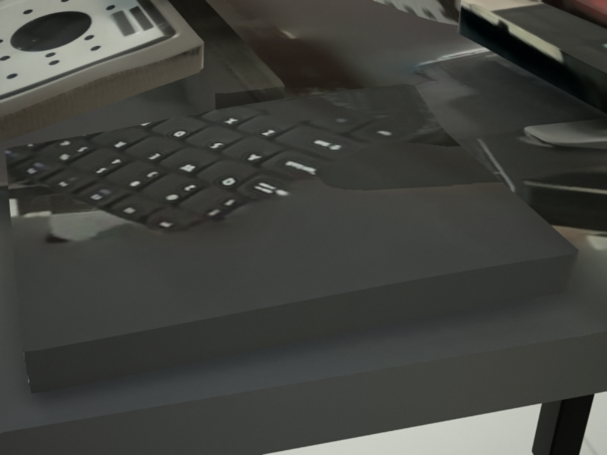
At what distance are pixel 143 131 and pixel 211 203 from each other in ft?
0.222

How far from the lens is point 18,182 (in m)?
0.374

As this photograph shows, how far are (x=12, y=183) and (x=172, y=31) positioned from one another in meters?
0.115

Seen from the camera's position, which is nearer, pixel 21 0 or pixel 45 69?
pixel 45 69

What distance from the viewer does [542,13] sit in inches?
20.58

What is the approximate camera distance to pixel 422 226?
1.131ft

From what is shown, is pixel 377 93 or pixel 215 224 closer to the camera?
pixel 215 224

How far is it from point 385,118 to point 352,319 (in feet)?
0.405

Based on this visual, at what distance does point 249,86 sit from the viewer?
44.0cm

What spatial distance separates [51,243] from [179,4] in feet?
0.745

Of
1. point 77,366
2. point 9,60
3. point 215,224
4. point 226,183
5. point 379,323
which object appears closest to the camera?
point 77,366

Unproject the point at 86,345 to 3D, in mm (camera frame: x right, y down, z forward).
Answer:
(-67, 36, 294)

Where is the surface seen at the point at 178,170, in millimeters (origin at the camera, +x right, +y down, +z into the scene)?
(-50, -23, 379)

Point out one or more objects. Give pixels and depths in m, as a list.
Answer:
- laptop keyboard [172,279]: 0.319 m

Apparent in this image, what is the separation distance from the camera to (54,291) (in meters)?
0.315

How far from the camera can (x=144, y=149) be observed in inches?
15.52

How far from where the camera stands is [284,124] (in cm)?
40.9

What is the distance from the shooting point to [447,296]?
0.327 metres
